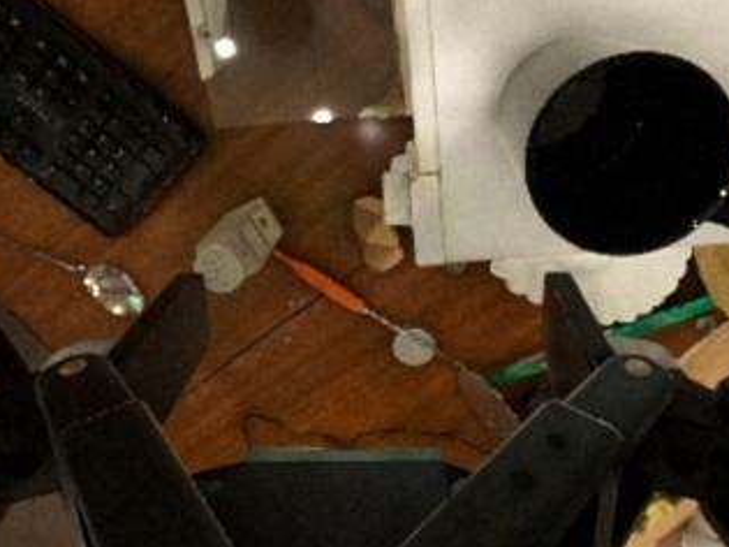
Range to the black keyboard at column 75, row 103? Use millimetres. 518 millimetres
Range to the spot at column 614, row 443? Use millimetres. 85 millimetres
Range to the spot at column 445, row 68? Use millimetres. 295 millimetres
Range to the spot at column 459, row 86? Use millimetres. 299 millimetres
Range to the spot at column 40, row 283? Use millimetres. 630 millimetres
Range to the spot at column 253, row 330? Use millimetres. 627 millimetres
